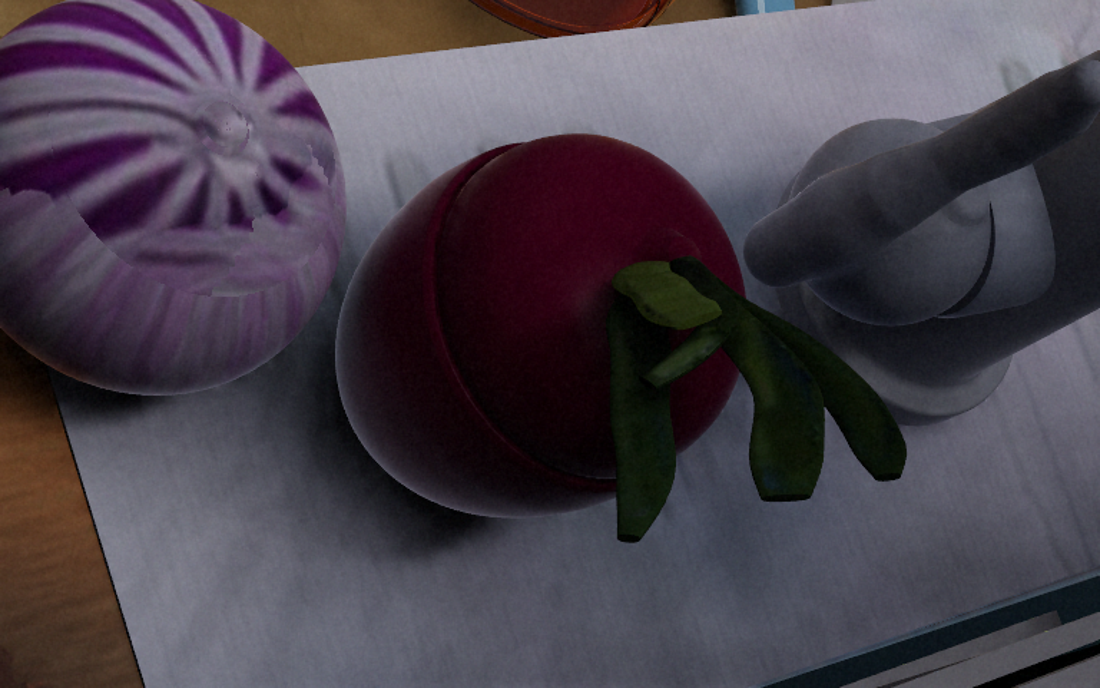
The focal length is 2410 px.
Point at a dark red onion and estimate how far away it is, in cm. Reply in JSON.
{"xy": [470, 349], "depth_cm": 32.8}
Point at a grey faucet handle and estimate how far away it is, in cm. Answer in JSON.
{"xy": [862, 238], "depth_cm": 36.2}
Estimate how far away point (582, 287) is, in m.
0.324
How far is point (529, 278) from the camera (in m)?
0.324
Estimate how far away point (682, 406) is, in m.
0.332
